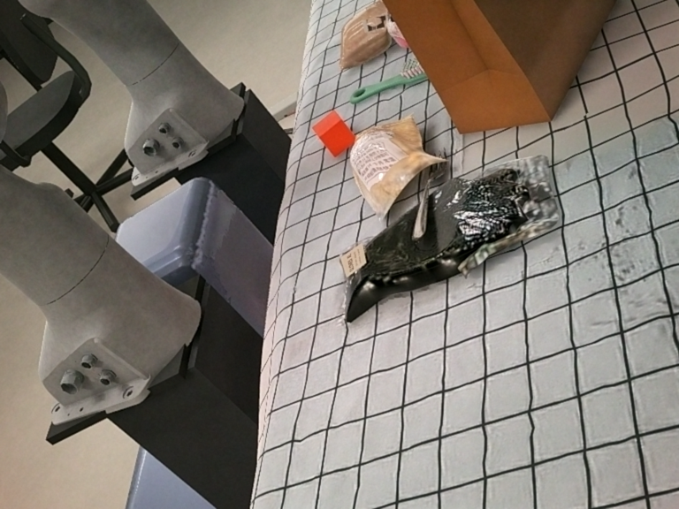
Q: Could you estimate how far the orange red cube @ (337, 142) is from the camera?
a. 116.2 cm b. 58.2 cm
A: a
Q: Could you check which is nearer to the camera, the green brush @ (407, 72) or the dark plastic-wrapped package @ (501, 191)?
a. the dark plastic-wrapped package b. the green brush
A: a
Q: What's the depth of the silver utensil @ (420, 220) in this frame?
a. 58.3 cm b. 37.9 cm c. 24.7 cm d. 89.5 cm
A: d
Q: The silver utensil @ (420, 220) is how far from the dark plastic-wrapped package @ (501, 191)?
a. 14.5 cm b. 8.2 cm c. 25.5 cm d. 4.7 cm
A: b
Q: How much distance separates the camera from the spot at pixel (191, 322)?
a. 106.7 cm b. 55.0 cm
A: a
